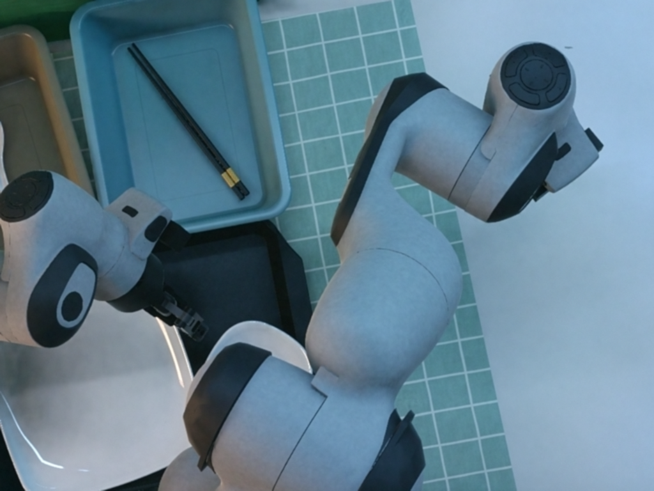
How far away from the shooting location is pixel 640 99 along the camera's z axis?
2.388m

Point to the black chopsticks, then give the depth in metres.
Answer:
(217, 153), 2.385 metres

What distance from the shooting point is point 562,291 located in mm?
2356

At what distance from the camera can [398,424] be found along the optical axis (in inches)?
64.71

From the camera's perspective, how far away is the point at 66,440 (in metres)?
2.338

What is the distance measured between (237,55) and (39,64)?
9.70 inches

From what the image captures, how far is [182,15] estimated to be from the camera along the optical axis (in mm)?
2387

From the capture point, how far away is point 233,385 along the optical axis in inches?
64.40

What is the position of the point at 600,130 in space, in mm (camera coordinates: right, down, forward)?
(338, -142, 2384)

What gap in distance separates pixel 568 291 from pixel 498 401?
160mm

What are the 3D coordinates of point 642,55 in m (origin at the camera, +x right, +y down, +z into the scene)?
(0.391, -0.236, 2.397)

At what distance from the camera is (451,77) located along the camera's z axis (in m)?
2.402

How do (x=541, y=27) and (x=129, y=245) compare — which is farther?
(x=541, y=27)

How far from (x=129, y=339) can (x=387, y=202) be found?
683 mm

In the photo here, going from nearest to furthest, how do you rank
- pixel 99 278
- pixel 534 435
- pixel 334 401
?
1. pixel 334 401
2. pixel 99 278
3. pixel 534 435

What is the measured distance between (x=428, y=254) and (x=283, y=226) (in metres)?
0.695

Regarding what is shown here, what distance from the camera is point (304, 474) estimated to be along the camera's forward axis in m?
1.623

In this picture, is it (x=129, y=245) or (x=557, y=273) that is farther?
(x=557, y=273)
